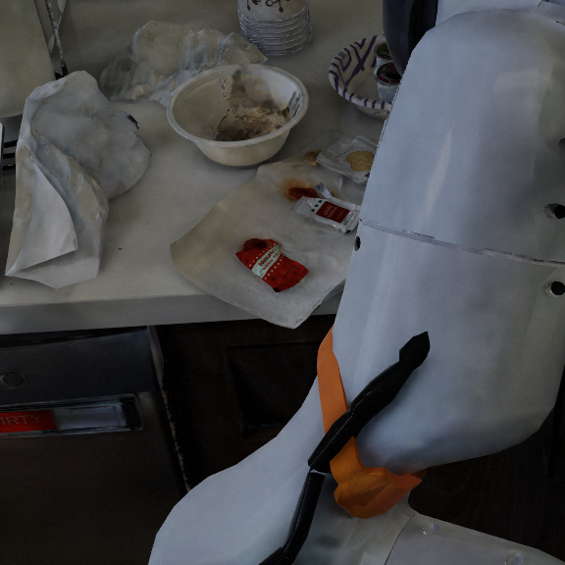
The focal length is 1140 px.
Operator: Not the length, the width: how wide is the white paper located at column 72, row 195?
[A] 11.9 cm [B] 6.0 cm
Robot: A
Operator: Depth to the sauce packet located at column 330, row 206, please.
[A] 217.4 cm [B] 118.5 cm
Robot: B
